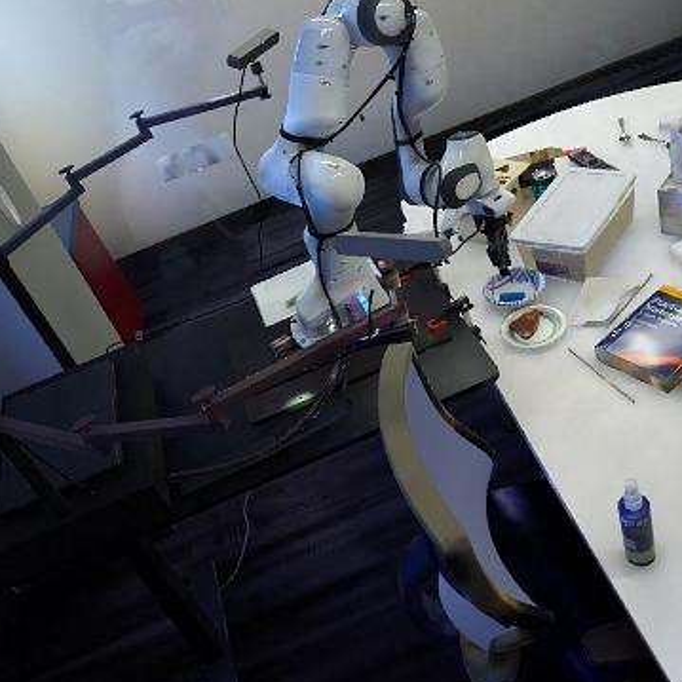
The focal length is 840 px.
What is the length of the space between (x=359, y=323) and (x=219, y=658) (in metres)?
1.467

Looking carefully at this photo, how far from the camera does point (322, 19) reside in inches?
61.02

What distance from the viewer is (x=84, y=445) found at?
4.217ft

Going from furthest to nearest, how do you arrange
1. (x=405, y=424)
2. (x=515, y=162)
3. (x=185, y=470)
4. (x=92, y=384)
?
1. (x=515, y=162)
2. (x=92, y=384)
3. (x=185, y=470)
4. (x=405, y=424)

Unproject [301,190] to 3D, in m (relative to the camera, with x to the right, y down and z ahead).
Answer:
(-0.074, -0.281, 1.572)

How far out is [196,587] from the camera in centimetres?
252.4

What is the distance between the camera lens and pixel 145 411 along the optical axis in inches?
69.42

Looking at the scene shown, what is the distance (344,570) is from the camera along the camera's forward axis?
2.511 meters

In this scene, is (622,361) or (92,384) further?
(92,384)

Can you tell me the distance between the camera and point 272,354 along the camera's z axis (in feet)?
6.185

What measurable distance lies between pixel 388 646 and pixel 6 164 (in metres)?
1.849

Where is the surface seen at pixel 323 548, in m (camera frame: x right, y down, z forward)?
(-0.051, 0.638, 2.600)

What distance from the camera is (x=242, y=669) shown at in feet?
7.772

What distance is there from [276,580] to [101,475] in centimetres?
108.9

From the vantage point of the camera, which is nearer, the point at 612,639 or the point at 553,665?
the point at 612,639

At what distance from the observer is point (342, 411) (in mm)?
1694

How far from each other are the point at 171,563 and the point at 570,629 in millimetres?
1507
